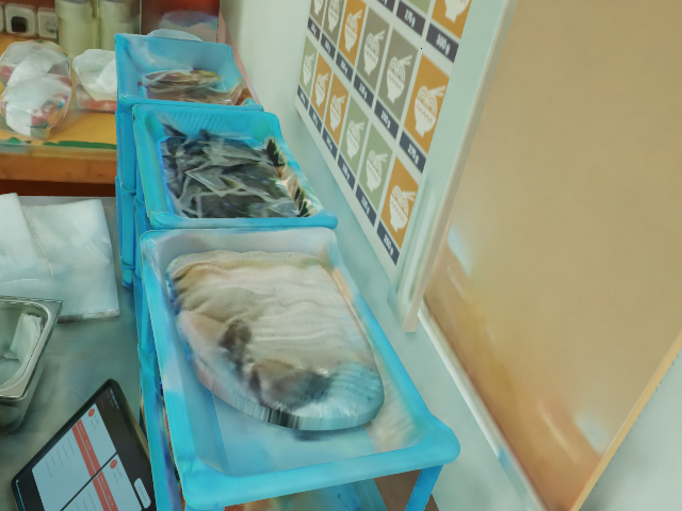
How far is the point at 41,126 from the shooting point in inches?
54.67

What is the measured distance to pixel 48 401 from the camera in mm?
816

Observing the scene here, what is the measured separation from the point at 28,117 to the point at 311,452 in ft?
3.866

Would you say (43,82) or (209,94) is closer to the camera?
(209,94)

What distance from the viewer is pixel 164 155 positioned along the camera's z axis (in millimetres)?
804

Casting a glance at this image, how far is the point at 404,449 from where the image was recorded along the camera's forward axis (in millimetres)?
443

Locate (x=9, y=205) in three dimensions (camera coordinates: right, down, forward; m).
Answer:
(-0.561, -0.084, 1.081)

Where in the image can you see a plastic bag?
(30, 103)

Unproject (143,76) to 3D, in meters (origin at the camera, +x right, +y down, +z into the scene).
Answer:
(-0.323, -0.294, 1.042)

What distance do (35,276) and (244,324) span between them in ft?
1.907

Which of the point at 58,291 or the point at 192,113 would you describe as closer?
the point at 192,113

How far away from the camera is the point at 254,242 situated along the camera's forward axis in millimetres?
641

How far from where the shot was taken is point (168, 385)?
470 millimetres

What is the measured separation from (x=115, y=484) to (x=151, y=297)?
8.48 inches

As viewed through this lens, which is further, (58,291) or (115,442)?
(58,291)

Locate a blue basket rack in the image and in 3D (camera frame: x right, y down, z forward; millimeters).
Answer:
(289, 170), at (-66, -108, 806)

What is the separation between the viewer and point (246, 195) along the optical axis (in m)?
0.756

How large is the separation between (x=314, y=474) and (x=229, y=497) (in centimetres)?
5.7

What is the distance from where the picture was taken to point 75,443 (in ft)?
2.241
